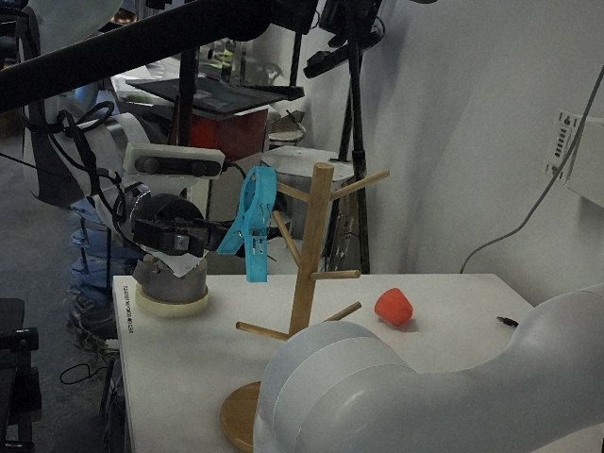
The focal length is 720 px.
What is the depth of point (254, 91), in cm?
199.9
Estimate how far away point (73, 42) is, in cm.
87.8
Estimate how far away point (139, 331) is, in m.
1.076
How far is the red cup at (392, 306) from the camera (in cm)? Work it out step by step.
True span ≈ 6.1 cm
Edge pixels: (381, 295), (406, 320)
Span in the image = √((406 - 381)² + (320 - 295)²) = 35 px
Depth = focal length × true span / span in the image = 720 × 6.1 / 35 = 125.5 cm
